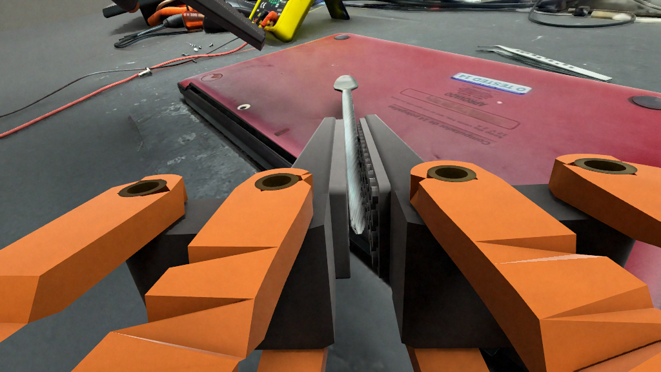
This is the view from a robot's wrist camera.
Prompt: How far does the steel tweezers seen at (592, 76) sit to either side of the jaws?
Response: 200 millimetres right

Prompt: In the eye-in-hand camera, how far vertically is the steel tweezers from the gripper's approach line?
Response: 17 millimetres up

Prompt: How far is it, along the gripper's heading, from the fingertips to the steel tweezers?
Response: roughly 151 millimetres

